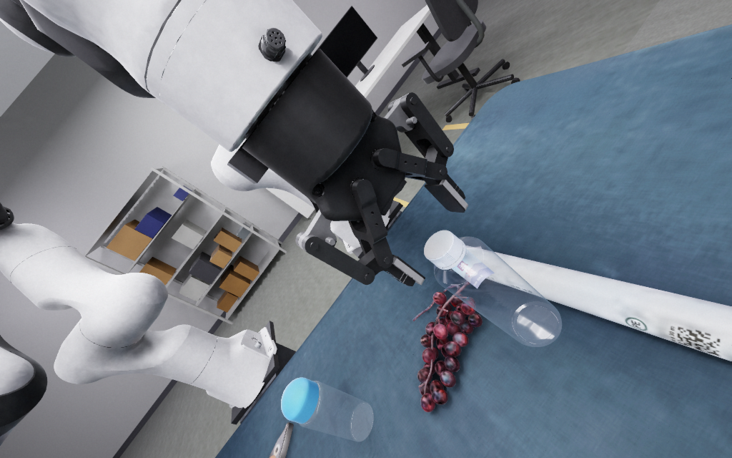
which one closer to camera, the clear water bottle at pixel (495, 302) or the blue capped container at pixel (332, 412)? The clear water bottle
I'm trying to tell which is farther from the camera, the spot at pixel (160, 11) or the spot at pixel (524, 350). The spot at pixel (524, 350)
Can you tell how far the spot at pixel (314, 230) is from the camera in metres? 0.189 m
